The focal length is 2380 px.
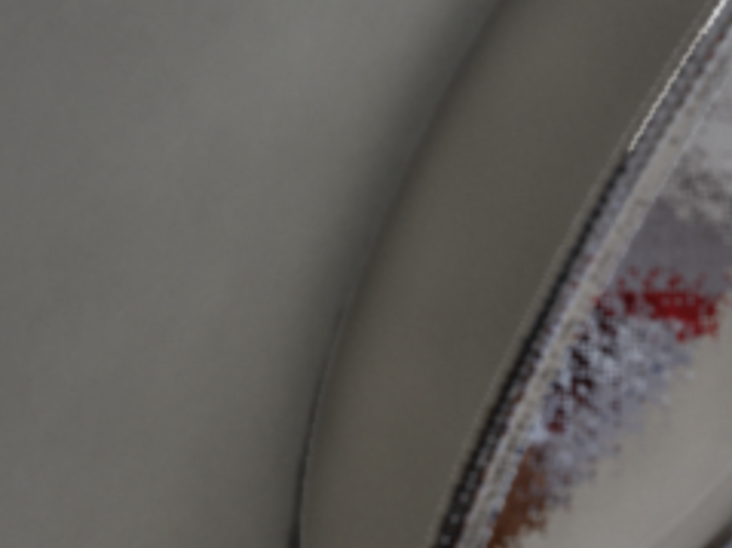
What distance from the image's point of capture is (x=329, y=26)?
165mm

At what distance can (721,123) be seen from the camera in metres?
0.214

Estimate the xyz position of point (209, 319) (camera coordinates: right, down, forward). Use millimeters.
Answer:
(-11, 3, 172)

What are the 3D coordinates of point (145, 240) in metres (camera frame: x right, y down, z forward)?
(-0.015, -0.002, 0.161)

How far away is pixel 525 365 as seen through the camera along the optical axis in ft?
0.489

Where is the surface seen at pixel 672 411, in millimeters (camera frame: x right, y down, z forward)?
(31, 14, 240)

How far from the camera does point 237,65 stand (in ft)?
0.523

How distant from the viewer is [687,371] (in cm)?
23.8

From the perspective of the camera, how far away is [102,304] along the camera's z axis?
6.35 inches

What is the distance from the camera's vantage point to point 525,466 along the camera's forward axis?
21.9cm

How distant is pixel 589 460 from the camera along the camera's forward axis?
23.0 centimetres

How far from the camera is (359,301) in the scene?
0.590ft
